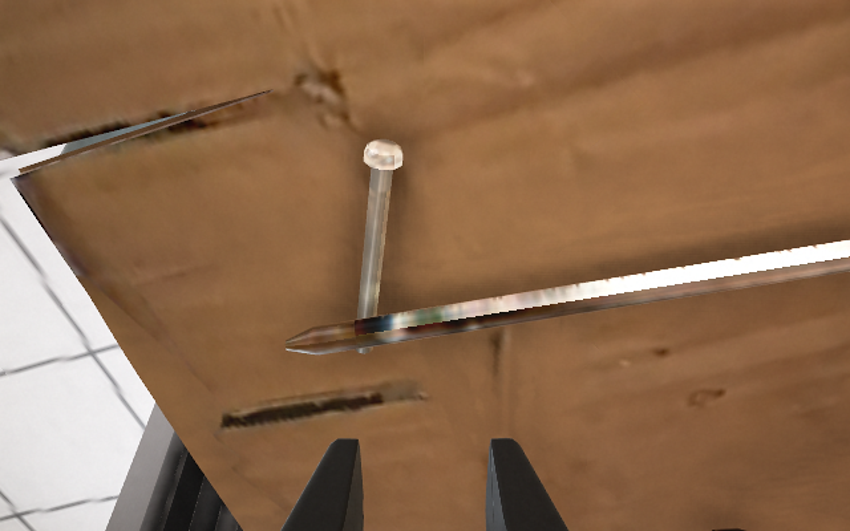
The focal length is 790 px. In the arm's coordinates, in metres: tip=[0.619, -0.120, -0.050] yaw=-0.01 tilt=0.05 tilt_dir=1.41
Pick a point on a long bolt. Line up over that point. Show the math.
Long bolt: pixel (384, 167)
Going straight down, the gripper lands at: (423, 333)
Offset right in the picture ~ -0.005 m
Offset up in the picture ~ 0.026 m
Picture right, in the arm's axes = (cos(yaw), sin(yaw)) = (cos(-0.01), sin(-0.01)) = (1.000, -0.010)
Picture up, in the arm's axes = (-sin(yaw), cos(yaw)) = (0.010, 1.000)
Move = offset right * picture right + offset up * picture up = -0.005 * (1.000, -0.010) + 0.026 * (0.010, 1.000) = (-0.005, 0.026) m
Goal = tip + move = (0.619, -0.120) + (-0.005, 0.026) = (0.614, -0.094) m
Length of the move = sqrt((-0.005)**2 + 0.026**2) = 0.026 m
Already lined up (within 0.02 m)? 0.026 >= 0.02, so no
